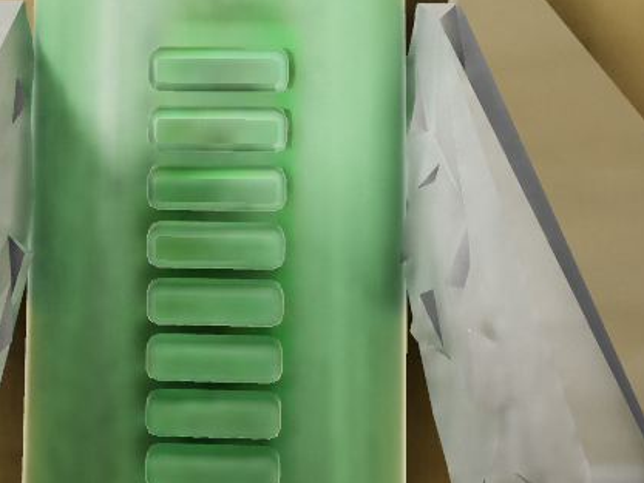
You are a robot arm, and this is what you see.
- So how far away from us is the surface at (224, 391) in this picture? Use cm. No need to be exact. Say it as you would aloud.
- seven centimetres
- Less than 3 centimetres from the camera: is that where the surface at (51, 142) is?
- no
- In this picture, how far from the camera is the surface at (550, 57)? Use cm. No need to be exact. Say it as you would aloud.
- six centimetres
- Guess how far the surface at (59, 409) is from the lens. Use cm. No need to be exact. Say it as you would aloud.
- seven centimetres
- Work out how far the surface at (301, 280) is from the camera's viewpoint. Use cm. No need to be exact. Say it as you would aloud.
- seven centimetres
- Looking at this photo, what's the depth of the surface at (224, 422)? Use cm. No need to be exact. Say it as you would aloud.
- seven centimetres
